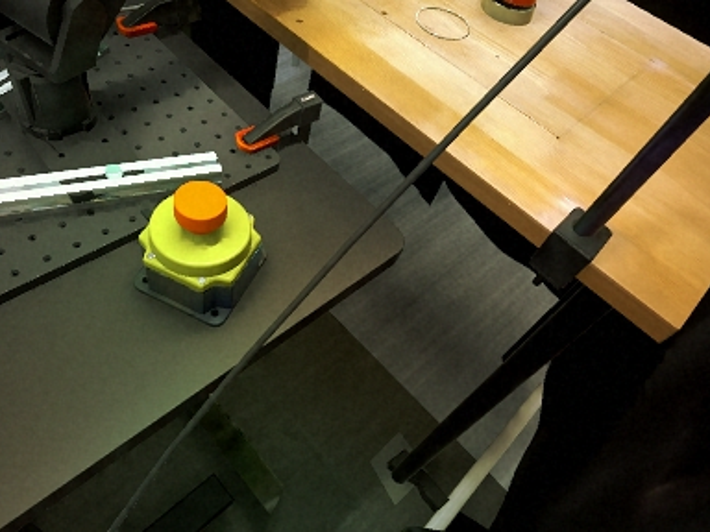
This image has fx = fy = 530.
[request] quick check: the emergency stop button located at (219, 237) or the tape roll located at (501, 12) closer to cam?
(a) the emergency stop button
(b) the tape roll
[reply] (a)
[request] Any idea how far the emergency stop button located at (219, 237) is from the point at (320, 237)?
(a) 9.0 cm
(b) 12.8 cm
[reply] (b)
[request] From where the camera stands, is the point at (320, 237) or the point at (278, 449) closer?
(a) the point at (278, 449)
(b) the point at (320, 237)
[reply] (b)
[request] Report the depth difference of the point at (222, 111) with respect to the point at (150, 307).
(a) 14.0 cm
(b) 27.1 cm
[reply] (a)
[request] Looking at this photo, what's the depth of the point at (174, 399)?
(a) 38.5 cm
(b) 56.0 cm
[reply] (a)
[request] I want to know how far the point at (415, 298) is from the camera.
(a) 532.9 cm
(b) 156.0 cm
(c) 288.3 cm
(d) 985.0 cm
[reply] (b)
